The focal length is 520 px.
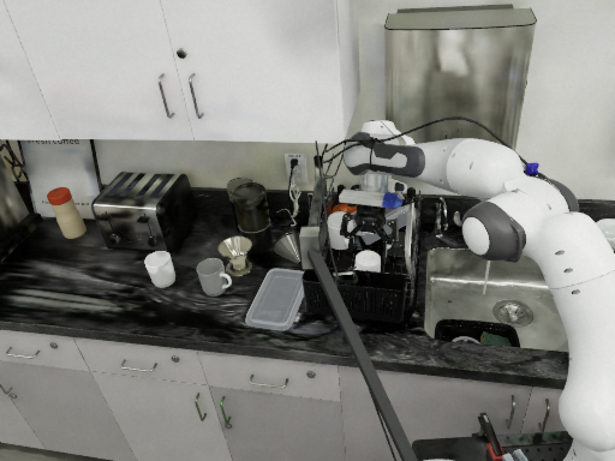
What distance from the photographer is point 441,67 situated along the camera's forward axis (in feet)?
4.118

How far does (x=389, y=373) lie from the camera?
1.355m

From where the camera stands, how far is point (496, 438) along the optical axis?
116.5 cm

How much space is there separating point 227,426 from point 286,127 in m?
0.973

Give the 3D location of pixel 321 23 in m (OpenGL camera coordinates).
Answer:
(0.030, 0.446, -1.127)

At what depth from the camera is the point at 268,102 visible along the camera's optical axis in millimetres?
1265

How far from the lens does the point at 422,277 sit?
1.547m

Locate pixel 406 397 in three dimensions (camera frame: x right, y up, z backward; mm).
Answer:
(265, -448, -1400)

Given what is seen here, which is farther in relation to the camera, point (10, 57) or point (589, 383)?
point (10, 57)

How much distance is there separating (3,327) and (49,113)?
26.22 inches

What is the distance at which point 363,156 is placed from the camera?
116.0 centimetres

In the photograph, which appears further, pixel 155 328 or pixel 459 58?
pixel 155 328

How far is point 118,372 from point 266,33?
1.105 m

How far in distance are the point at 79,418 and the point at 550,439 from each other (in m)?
1.517

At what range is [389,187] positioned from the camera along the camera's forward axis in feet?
4.335

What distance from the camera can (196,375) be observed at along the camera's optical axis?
5.053 ft

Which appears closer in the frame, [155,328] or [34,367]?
[155,328]
